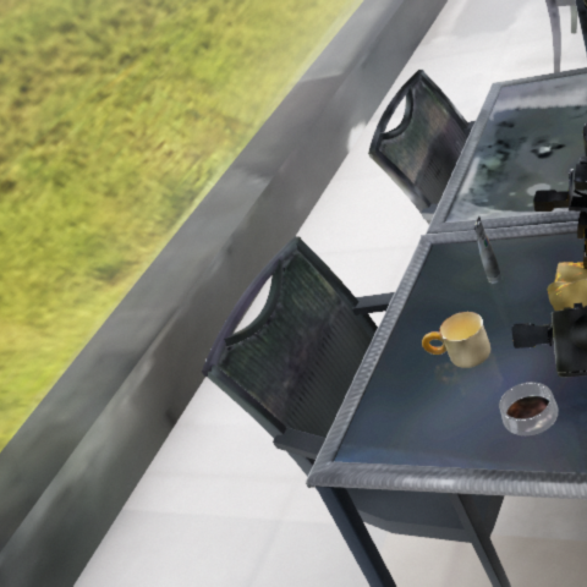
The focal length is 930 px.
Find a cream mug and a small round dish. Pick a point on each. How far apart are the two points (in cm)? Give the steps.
Cream mug: pixel (466, 349), depth ≈ 193.8 cm
Small round dish: pixel (522, 407), depth ≈ 180.7 cm
Gap across the image ≈ 14.3 cm
Depth gap = 193.8 − 180.7 = 13.1 cm
Total distance = √(gap across the image² + depth gap²) = √(14.3² + 13.1²) = 19.4 cm
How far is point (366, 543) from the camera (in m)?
1.99
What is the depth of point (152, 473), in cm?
317.3
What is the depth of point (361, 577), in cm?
253.9
